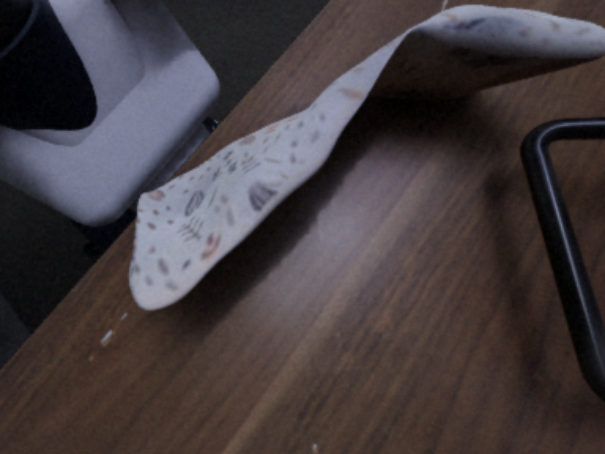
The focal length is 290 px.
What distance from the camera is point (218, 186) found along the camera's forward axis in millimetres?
113

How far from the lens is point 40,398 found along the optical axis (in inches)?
5.03

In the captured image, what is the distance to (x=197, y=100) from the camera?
1.335ft

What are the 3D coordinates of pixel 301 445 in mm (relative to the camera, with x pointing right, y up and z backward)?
(-4, -87, -131)

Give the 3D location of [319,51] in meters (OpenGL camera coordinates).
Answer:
(0.007, 0.114, -0.180)

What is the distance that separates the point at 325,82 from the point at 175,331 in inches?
6.36

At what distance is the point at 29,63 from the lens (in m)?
0.222

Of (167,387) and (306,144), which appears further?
(167,387)

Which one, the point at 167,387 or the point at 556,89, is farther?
the point at 556,89

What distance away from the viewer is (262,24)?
127.2cm

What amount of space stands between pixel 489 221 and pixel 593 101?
0.290 ft

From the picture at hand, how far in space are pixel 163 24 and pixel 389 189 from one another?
0.386 metres

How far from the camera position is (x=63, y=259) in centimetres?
98.2

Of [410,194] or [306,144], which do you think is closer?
[306,144]

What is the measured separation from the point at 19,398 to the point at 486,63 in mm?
253

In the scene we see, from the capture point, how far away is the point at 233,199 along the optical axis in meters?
0.099

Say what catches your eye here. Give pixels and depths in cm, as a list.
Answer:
- white speckled case (509, 52): 11.4 cm

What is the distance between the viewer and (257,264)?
0.483 feet
